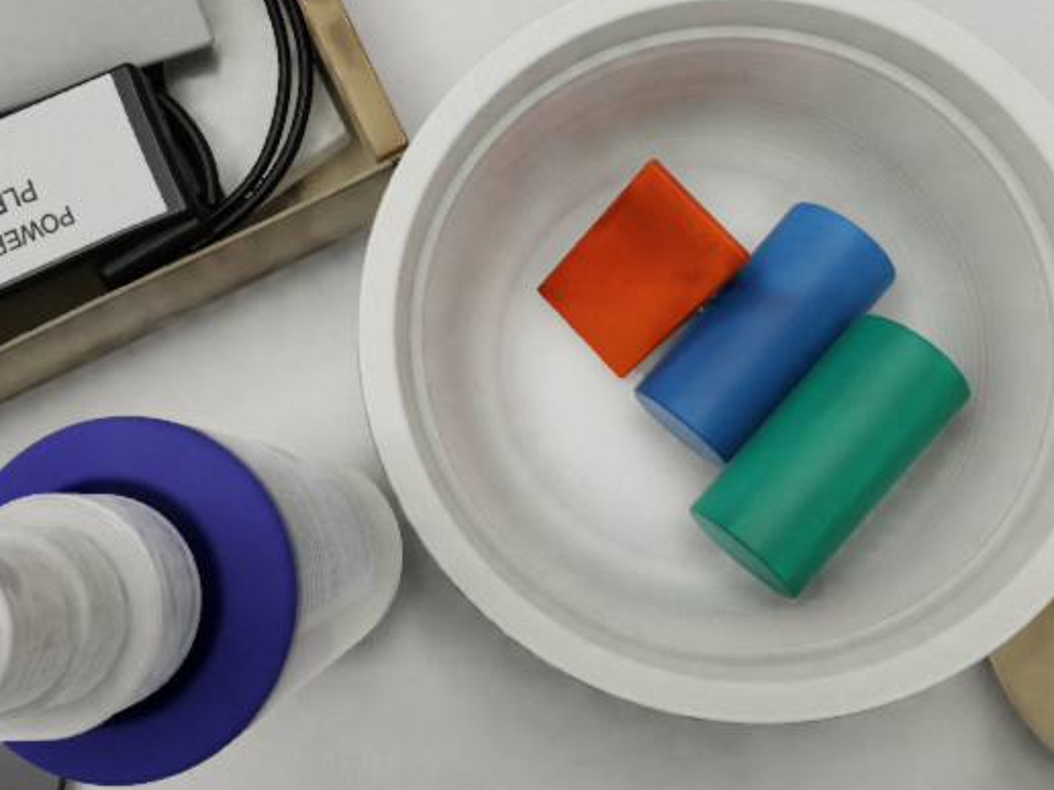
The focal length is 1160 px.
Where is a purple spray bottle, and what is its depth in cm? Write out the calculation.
Location: (299, 546)
Opposite edges: (159, 418), (222, 749)
Apparent size = √((222 − 159)² + (749 − 418)²) = 337 px
True size ≈ 4.6 cm
Depth = focal length × true size / apparent size = 1160 × 4.6 / 337 = 15.8 cm
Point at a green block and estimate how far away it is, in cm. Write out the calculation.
Location: (865, 384)
Opposite edges: (735, 561), (927, 340)
Apparent size = √((927 − 735)² + (561 − 340)²) = 293 px
True size ≈ 6.3 cm
Depth = focal length × true size / apparent size = 1160 × 6.3 / 293 = 24.9 cm
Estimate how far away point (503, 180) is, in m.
0.269
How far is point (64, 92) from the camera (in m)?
0.278
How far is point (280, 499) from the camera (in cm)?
16.8
